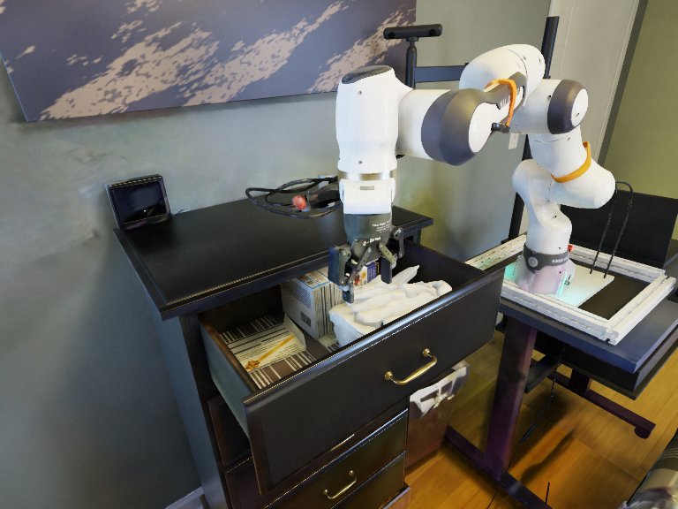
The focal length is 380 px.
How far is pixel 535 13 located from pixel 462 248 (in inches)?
44.11

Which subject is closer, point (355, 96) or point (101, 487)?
point (355, 96)

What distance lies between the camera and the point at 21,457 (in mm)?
1058

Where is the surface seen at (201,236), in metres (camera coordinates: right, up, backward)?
(-0.331, 0.044, -0.917)

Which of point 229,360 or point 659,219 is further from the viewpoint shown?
point 659,219

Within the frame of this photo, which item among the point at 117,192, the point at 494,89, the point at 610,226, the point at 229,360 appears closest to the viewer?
the point at 494,89

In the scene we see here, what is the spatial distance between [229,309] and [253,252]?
0.159 metres

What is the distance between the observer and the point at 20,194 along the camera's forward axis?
0.867 meters

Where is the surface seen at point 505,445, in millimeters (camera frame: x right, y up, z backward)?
(617, -709, -1411)

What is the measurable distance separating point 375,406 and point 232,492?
0.471 m

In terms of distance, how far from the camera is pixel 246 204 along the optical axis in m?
1.131

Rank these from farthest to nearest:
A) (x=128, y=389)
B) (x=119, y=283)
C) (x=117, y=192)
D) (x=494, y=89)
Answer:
(x=128, y=389) → (x=119, y=283) → (x=117, y=192) → (x=494, y=89)

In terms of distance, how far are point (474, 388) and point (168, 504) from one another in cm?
149.8

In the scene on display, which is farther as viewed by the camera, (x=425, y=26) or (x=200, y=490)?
(x=200, y=490)

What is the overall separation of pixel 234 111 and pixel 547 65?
1.042 m

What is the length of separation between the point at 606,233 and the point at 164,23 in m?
1.567

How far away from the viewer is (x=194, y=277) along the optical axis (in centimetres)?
73.2

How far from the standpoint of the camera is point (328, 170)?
1343 millimetres

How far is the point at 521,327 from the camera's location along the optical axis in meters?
1.211

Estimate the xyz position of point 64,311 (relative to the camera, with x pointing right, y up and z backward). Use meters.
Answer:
(-0.720, -0.150, -1.000)

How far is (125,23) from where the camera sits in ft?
2.764

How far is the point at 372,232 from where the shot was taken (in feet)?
1.874

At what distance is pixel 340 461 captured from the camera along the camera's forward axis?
1.107 m
